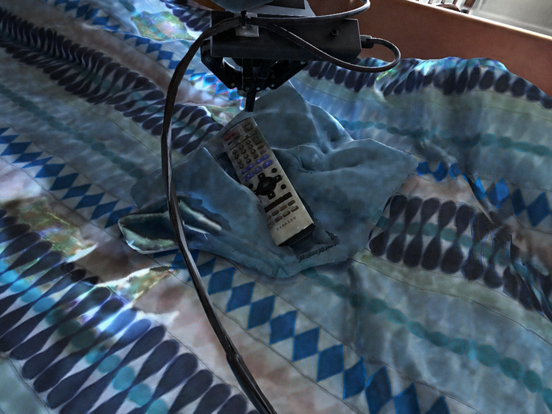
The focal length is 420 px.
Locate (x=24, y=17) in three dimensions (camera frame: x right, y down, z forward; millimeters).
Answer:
(-468, -352, 783)

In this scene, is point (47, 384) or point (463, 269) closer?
point (47, 384)

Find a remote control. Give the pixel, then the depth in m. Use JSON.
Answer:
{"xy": [252, 165], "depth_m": 0.495}

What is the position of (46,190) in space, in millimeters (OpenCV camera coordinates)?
(-269, -19, 493)

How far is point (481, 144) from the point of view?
501mm

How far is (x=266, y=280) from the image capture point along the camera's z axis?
0.415 m

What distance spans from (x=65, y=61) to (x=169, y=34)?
19.0cm

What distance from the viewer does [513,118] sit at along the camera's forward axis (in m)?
0.503

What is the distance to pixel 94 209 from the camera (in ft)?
1.567

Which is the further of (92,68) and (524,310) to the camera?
(92,68)

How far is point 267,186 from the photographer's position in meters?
0.470

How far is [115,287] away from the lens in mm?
399

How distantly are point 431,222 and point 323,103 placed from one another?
33.1 cm

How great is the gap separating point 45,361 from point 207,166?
23.8 cm

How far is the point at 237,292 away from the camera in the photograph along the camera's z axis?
0.398 meters

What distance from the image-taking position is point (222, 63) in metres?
0.493

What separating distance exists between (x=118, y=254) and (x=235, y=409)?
0.200 m

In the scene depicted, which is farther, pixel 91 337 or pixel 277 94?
pixel 277 94
